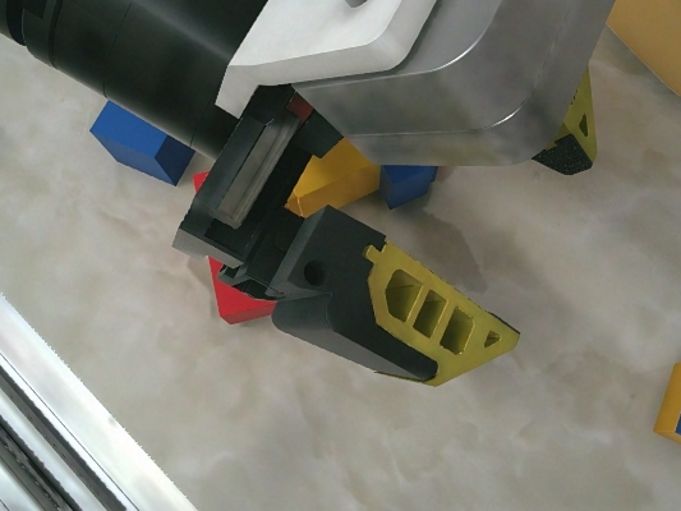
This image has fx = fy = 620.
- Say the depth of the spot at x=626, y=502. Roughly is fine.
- approximately 0.25m
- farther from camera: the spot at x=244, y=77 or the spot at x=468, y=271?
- the spot at x=468, y=271
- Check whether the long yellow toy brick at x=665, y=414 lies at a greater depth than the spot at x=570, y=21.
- yes
